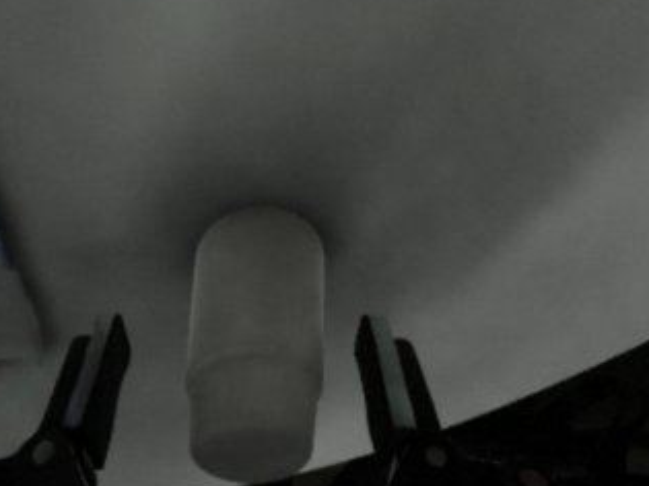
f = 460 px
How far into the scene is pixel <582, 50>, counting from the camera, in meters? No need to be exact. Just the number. 0.12
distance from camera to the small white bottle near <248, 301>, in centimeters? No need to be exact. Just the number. 12
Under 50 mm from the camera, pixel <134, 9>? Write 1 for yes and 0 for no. 0
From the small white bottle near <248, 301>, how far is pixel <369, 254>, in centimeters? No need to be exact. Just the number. 6
